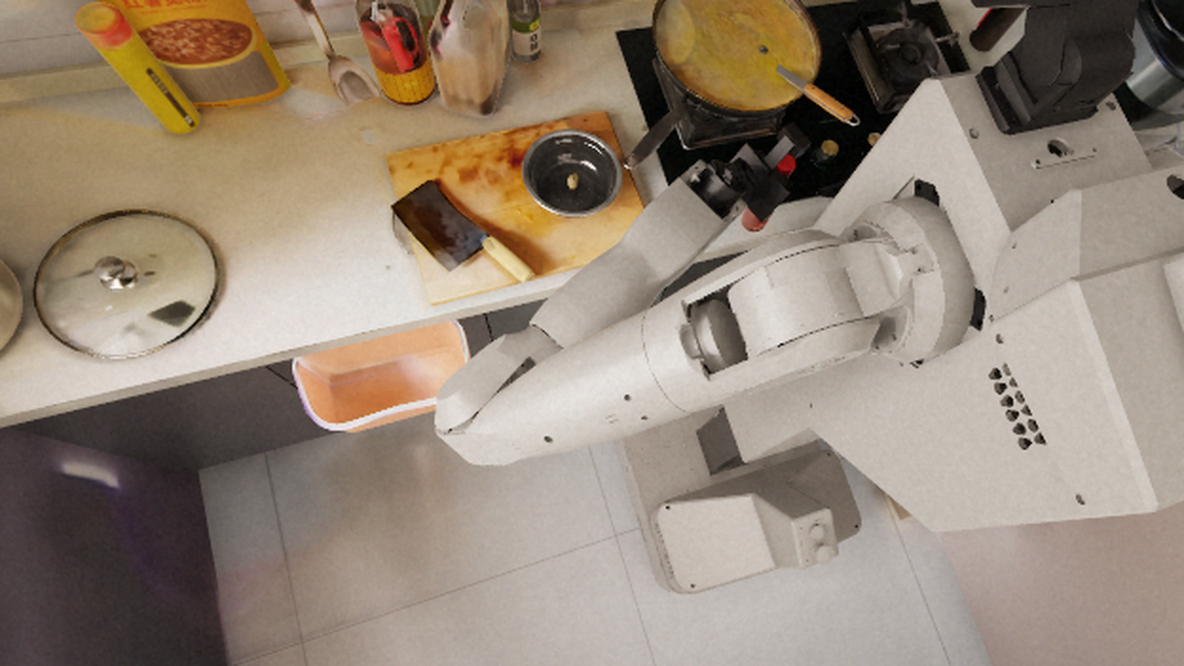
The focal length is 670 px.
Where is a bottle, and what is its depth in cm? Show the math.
Position in the image: (405, 40)
Edges: (368, 54), (423, 36)
Size in pixels = √((423 - 368)² + (54 - 36)²) = 58 px
True size ≈ 9.9 cm
Depth = focal length · true size / size in pixels = 670 · 9.9 / 58 = 114.4 cm
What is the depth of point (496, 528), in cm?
181.2
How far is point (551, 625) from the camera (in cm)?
177.0
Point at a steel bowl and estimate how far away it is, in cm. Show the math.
Position in the image: (543, 181)
Edges: (521, 173), (622, 173)
Size in pixels = 622 - 521 = 101 px
True size ≈ 17.7 cm
Depth = focal length · true size / size in pixels = 670 · 17.7 / 101 = 117.4 cm
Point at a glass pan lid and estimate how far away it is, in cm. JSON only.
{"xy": [154, 295], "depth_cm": 105.7}
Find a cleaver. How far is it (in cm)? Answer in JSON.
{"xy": [452, 236], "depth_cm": 118.2}
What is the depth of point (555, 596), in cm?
179.1
